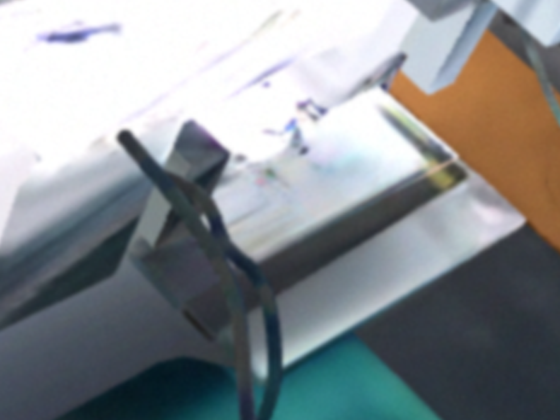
Q: I'm trying to figure out if the spot at (539,3) or the sewing machine at (42,73) is closer to the camera. Which?
[A] the sewing machine at (42,73)
[B] the spot at (539,3)
A: [A]
Q: I'm trying to figure out if the spot at (95,39) or the spot at (363,312) is closer to the camera. Which?
[A] the spot at (95,39)
[B] the spot at (363,312)
A: [A]
Q: Estimate the distance between the camera and the spot at (143,80).
[A] 0.41 meters
[B] 0.78 meters
[C] 1.48 meters
[D] 0.21 meters
A: [C]
Q: How far off is the spot at (286,380) from whoever took this picture?
[A] 1.70 meters
[B] 3.33 meters
[C] 6.54 meters
A: [A]
Q: what's the real distance the spot at (143,80) to the sewing machine at (42,73)
[A] 0.30 meters
[B] 0.18 meters
[C] 0.11 meters
[D] 0.50 meters
A: [C]
Q: how far away is the spot at (146,370) from the camera in this shot
[A] 2.56 meters
[B] 1.64 meters
A: [B]
Q: Compute the depth of the spot at (469,44) in camera coordinates.
[A] 1.82 meters
[B] 2.68 meters
A: [A]
